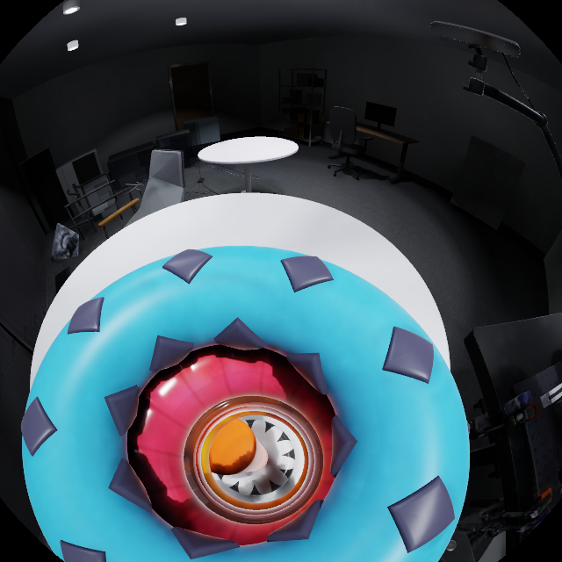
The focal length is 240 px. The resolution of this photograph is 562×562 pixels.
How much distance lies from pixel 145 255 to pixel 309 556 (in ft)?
2.08

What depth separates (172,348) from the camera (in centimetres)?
4.9

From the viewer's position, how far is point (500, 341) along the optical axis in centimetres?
35.7

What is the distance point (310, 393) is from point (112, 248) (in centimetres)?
70.7

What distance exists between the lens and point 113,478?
0.086 ft

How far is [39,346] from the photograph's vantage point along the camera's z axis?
34.2 centimetres

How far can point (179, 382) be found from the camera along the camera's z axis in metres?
0.06

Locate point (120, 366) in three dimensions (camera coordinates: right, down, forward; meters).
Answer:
(-0.033, 0.018, 0.041)

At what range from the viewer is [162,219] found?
65.6cm

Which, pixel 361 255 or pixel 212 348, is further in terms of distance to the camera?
pixel 361 255

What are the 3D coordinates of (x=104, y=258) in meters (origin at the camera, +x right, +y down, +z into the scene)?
(-0.475, -0.060, 0.540)

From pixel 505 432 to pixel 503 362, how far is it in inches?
5.72

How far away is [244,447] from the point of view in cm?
12.1

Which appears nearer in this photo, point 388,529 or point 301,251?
point 388,529

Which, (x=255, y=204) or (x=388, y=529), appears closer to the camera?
(x=388, y=529)

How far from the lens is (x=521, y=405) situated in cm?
21.0

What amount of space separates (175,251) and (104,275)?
0.643 ft
